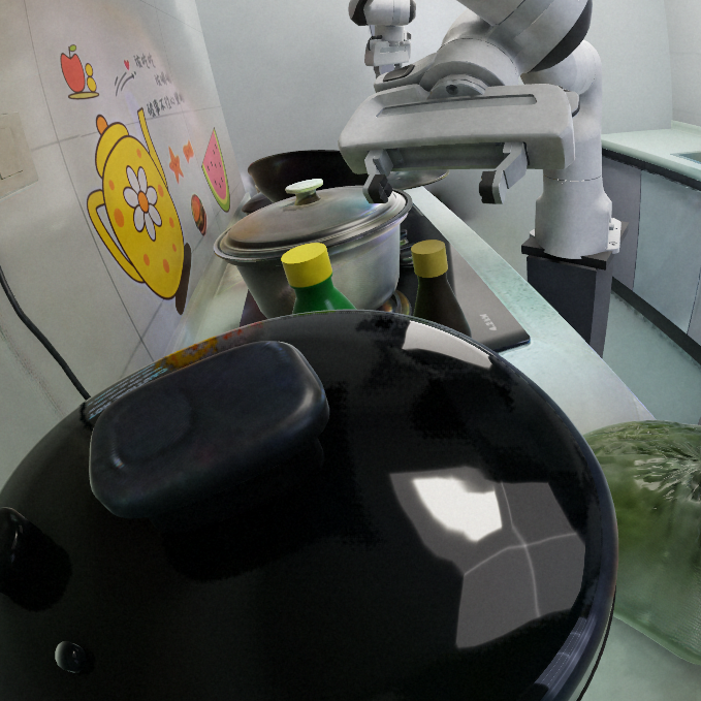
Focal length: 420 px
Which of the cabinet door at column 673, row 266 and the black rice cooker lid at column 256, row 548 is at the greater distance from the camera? the cabinet door
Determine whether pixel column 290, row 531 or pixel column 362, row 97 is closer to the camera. Pixel column 290, row 531, it seems.
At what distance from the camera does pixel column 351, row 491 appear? Close to 13.1 cm.
